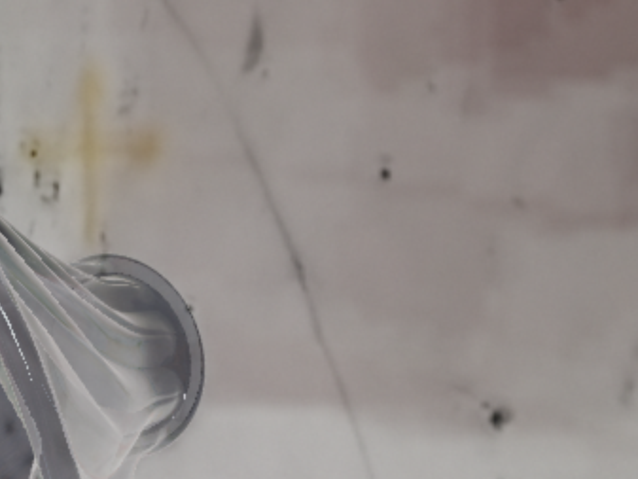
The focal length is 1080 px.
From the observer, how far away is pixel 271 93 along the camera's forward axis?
0.149 meters

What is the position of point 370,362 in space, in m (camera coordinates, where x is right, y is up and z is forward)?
(0.007, -0.017, 0.148)

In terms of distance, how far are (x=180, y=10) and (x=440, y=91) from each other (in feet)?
0.130

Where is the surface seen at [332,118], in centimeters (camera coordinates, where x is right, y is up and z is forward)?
(0.2, 1.6, 14.6)

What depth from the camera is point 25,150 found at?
167 mm

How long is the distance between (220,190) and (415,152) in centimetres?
2.9

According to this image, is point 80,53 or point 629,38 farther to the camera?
point 80,53

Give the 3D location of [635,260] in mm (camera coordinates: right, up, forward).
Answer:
(37, -3, 133)

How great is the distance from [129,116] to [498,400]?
6.6 centimetres

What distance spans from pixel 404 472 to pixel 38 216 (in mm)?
68

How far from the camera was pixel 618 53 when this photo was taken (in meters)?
0.131

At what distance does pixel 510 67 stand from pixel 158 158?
0.052 meters

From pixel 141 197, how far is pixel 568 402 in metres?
0.066

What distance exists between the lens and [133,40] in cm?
15.7

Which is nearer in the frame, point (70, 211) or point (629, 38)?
point (629, 38)

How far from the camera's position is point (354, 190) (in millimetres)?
146

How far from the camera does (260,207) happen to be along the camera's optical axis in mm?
152

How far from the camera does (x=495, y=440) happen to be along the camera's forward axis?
143 mm

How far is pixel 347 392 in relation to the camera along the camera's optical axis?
5.91 inches

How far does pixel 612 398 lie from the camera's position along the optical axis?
136 mm
